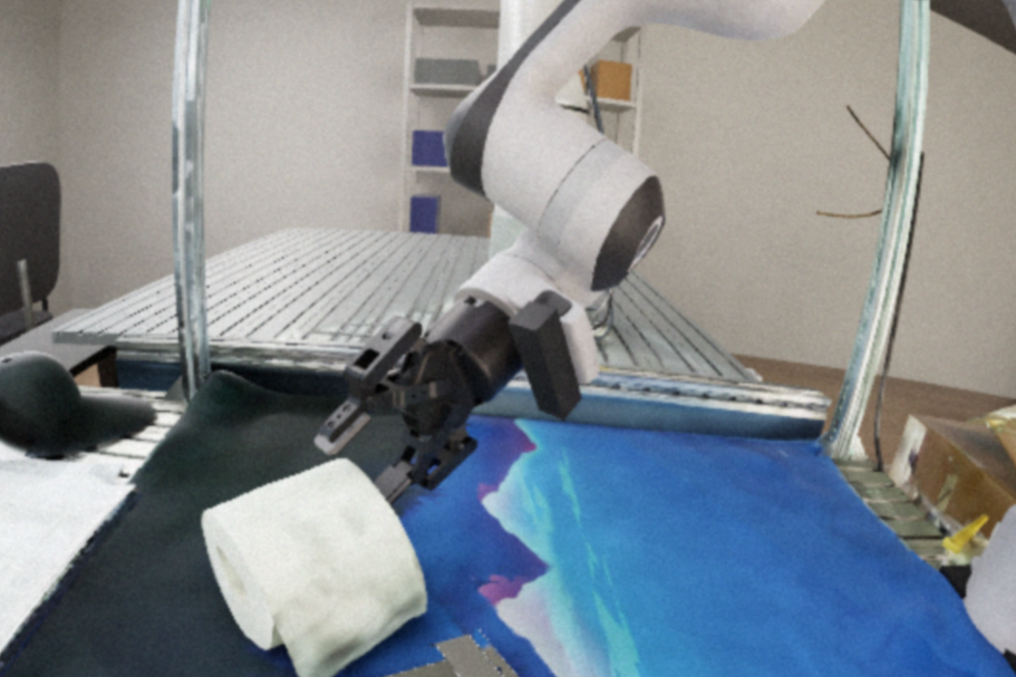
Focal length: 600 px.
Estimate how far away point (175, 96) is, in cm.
58.5
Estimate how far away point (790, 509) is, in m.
0.566
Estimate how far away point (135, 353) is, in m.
0.761
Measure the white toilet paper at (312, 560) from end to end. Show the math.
Physical size ≈ 12.9 cm
Opposite edges: (274, 483), (360, 655)
Size in pixels = sqrt((360 - 274)^2 + (655 - 483)^2) = 192 px
